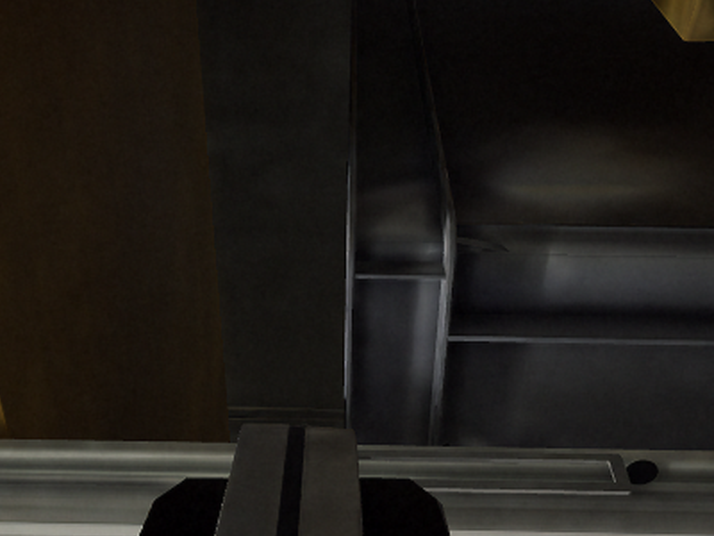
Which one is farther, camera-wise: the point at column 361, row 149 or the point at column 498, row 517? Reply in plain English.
Of the point at column 361, row 149 and the point at column 498, row 517, the more distant from the viewpoint is the point at column 361, row 149.
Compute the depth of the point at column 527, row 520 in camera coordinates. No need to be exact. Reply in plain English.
The point at column 527, row 520 has a depth from the camera of 39 cm.
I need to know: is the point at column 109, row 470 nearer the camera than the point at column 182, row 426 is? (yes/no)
Yes.
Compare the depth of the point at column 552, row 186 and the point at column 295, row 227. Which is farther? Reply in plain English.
Between the point at column 295, row 227 and the point at column 552, row 186, the one that lies farther from the camera is the point at column 295, row 227.
